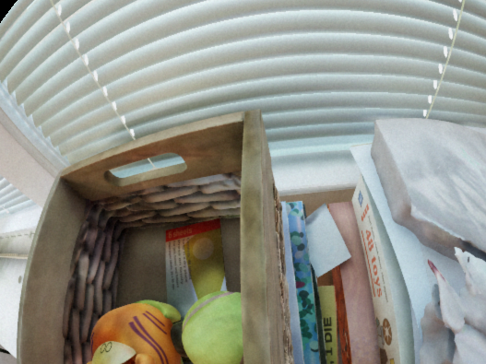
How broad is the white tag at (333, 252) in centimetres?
about 3.3 centimetres
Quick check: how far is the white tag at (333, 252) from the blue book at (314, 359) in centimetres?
about 9.9 centimetres
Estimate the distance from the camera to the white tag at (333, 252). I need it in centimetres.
about 21.0 centimetres
